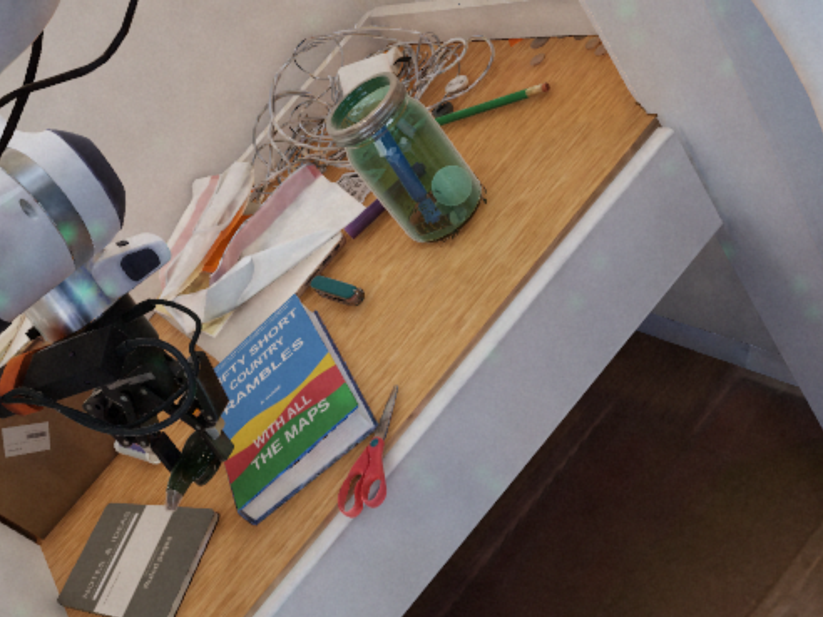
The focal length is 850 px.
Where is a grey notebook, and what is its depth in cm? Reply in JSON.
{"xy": [138, 550], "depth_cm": 92.5}
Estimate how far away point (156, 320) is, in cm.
127.3
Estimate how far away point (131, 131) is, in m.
1.210
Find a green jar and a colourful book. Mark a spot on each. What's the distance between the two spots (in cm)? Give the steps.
Green jar: at (405, 156), depth: about 84.1 cm
Colourful book: at (286, 400), depth: about 86.6 cm
Difference across the image: about 26.9 cm
Depth difference = 86.6 - 84.1 = 2.5 cm
Distance = sqrt(difference across the image^2 + depth difference^2) = sqrt(26.9^2 + 2.5^2) = 27.0 cm
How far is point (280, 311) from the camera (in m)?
0.977
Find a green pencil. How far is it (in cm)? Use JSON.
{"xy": [464, 116], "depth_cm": 103.5}
